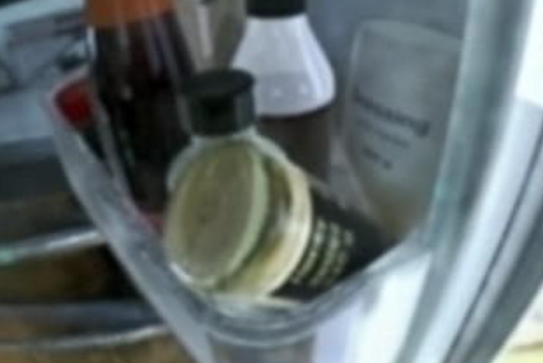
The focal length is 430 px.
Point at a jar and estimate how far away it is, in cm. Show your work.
Position in the image: (293, 253)
Endpoints: (233, 299), (310, 175)
Size in pixels = √((310 − 233)² + (299 − 175)²) = 146 px
Actual size ≈ 5.4 cm
Depth = focal length × actual size / size in pixels = 430 × 5.4 / 146 = 15.9 cm
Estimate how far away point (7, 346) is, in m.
0.68
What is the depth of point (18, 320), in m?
0.70
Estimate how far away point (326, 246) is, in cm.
15.9
